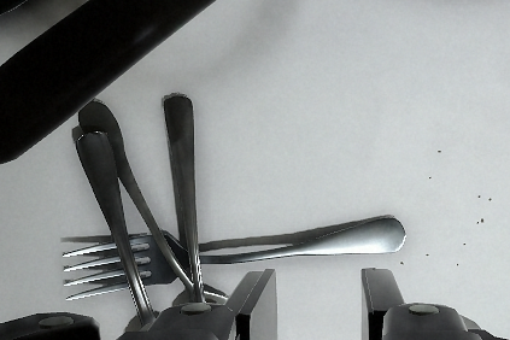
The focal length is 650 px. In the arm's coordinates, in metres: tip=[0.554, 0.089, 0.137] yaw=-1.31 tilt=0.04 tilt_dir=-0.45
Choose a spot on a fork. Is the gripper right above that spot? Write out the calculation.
Fork: pixel (391, 239)
Going straight down, the gripper lands at: (321, 224)
Error right in the picture ≈ 0.036 m
Error up in the picture ≈ -0.006 m
Picture right, in the arm's axes = (cos(yaw), sin(yaw)) = (cos(-1.31), sin(-1.31)) = (0.258, -0.966)
Picture up, in the arm's axes = (-sin(yaw), cos(yaw)) = (0.966, 0.258)
Move = error right · picture right + error up · picture up = 0.036 · (0.258, -0.966) + (-0.006) · (0.966, 0.258) = (0.003, -0.036) m
Goal = tip + move = (0.554, 0.089) + (0.003, -0.036) = (0.557, 0.053) m
Length of the move = √(0.003² + (-0.036)²) = 0.036 m
Lined up (within 0.02 m)? 0.036 ≥ 0.02, so no
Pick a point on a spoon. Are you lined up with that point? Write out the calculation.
Spoon: pixel (104, 166)
Going straight down, the gripper lands at: (321, 224)
Error right in the picture ≈ -0.110 m
Error up in the picture ≈ 0.030 m
Picture right, in the arm's axes = (cos(yaw), sin(yaw)) = (cos(-1.31), sin(-1.31)) = (0.258, -0.966)
Picture up, in the arm's axes = (-sin(yaw), cos(yaw)) = (0.966, 0.258)
Move = error right · picture right + error up · picture up = -0.110 · (0.258, -0.966) + 0.030 · (0.966, 0.258) = (0.001, 0.114) m
Goal = tip + move = (0.554, 0.089) + (0.001, 0.114) = (0.555, 0.203) m
Length of the move = √(0.001² + 0.114²) = 0.114 m
Lined up (within 0.02 m)? 0.114 ≥ 0.02, so no
